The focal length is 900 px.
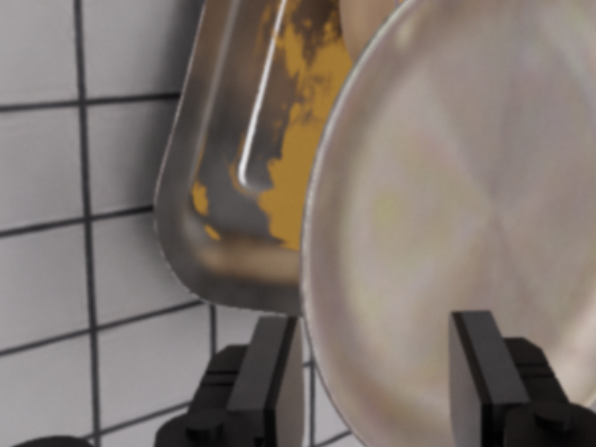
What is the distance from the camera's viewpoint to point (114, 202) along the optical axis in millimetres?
307

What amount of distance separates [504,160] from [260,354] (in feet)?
0.402

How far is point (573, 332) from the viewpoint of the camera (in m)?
0.268

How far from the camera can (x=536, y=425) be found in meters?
0.110

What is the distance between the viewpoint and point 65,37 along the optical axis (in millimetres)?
284

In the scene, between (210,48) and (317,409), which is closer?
(210,48)

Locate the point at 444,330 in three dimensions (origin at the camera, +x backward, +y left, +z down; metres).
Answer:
(-0.238, -0.039, 0.028)

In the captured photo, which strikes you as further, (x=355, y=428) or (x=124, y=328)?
(x=124, y=328)

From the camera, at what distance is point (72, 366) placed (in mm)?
309

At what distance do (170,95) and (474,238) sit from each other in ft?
0.415

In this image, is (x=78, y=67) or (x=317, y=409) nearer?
(x=78, y=67)

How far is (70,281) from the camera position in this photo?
0.302 metres

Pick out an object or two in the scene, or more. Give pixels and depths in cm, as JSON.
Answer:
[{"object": "silver plate", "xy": [547, 202], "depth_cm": 25.1}]

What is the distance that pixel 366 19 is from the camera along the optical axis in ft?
0.986

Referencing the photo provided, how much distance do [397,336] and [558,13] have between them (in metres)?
0.097

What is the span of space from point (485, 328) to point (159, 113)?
0.630ft

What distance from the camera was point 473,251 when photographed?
0.782 ft

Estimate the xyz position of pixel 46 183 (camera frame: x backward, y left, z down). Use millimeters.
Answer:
(-291, 79, -13)
